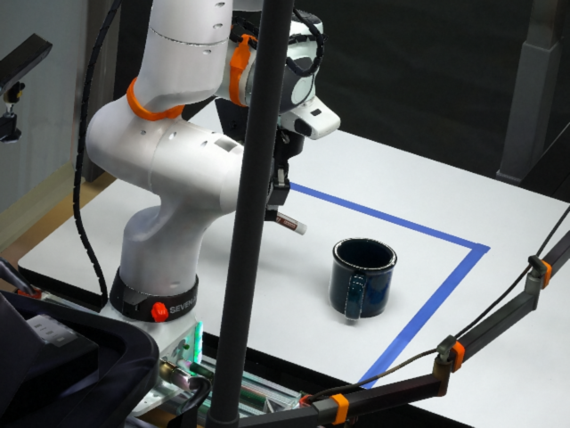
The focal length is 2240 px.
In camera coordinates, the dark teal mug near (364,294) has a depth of 3.57 m.
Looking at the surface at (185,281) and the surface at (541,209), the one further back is the surface at (541,209).
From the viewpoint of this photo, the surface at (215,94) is 3.39 m away.
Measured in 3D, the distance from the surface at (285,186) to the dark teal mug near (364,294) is 0.23 m.
